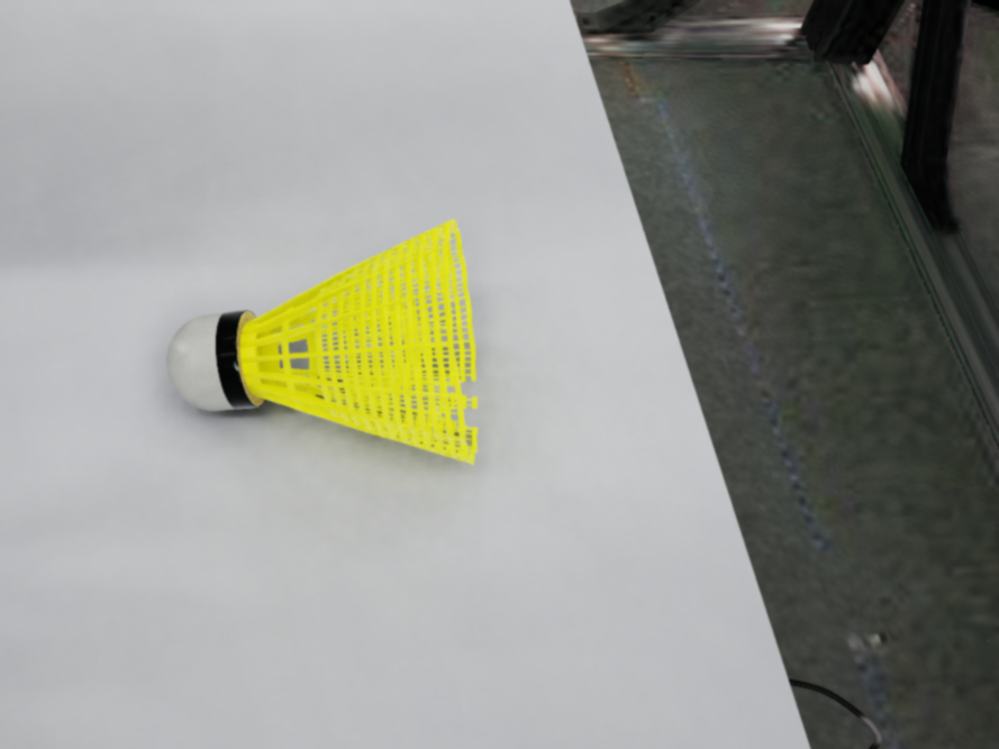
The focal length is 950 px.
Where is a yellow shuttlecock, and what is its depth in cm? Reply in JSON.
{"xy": [246, 353], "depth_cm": 23.5}
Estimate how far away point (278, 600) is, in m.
0.228
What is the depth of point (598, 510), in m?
0.248
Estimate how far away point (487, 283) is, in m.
0.286
